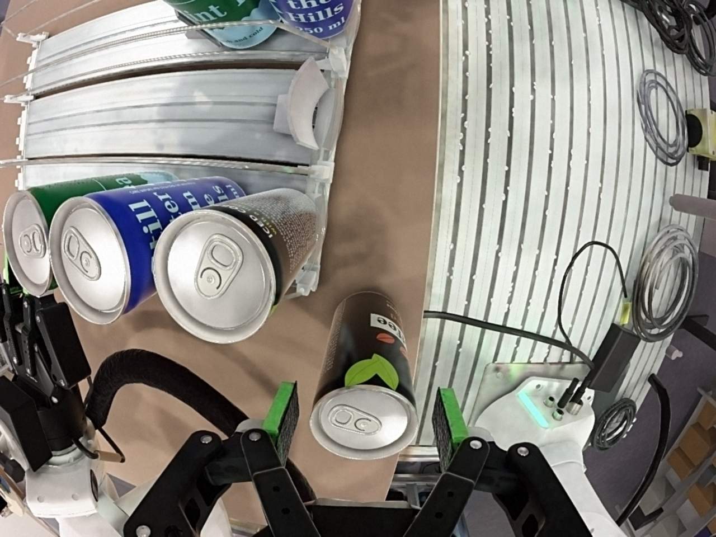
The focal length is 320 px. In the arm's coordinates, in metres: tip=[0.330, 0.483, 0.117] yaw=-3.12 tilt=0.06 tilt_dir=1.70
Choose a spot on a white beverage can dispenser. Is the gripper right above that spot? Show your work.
White beverage can dispenser: at (218, 104)
Going straight down, the gripper lands at: (368, 319)
Error right in the image ~ -0.113 m
Error up in the image ~ 0.163 m
Image right, in the arm's axes = (cos(yaw), sin(yaw)) = (cos(-3.12), sin(-3.12)) = (-1.000, -0.022)
Image up, in the arm's axes = (-sin(yaw), cos(yaw)) = (0.022, -1.000)
Move = error right * image right + error up * image up = -0.113 * (-1.000, -0.022) + 0.163 * (0.022, -1.000) = (0.117, -0.161) m
Goal = tip + move = (0.330, 0.483) + (0.117, -0.161) = (0.447, 0.322) m
Distance to move = sqrt(0.117**2 + (-0.161)**2) = 0.199 m
Lined up (within 0.02 m)? 0.199 >= 0.02, so no
